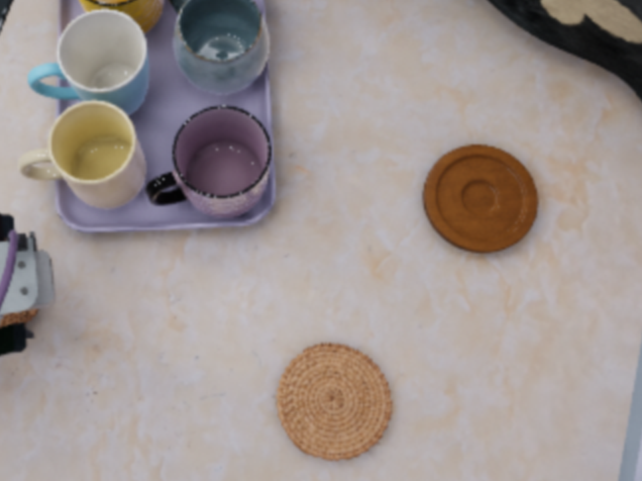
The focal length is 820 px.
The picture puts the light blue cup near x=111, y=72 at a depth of 32.8 inches.
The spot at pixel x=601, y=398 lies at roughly 32.1 inches from the camera.
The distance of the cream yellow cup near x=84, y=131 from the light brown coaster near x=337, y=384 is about 13.6 inches.
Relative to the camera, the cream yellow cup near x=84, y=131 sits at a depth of 30.7 inches.
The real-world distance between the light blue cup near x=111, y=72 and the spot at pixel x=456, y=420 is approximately 19.2 inches.
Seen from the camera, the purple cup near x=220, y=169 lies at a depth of 32.3 inches.
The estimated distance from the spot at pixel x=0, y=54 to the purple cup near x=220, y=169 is 10.8 inches.
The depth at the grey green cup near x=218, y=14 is 33.1 inches.
